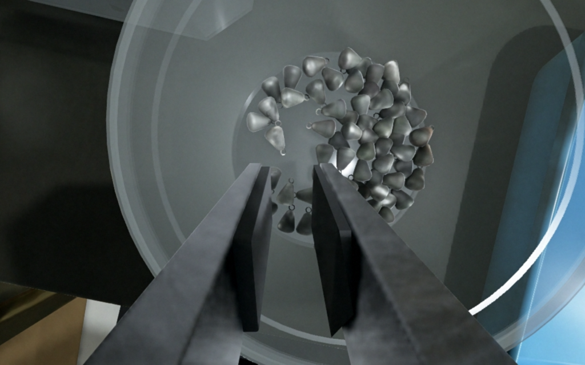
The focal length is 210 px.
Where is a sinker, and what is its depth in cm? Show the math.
Location: (308, 63)
Opposite edges: (303, 72), (320, 57)
Size in the image = √((320 − 303)² + (72 − 57)²) = 23 px
Physical size ≈ 1.0 cm
Depth = focal length × physical size / size in the image = 210 × 1.0 / 23 = 9.1 cm
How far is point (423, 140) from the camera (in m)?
0.098
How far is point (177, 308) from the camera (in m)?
0.022
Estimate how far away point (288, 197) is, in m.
0.100
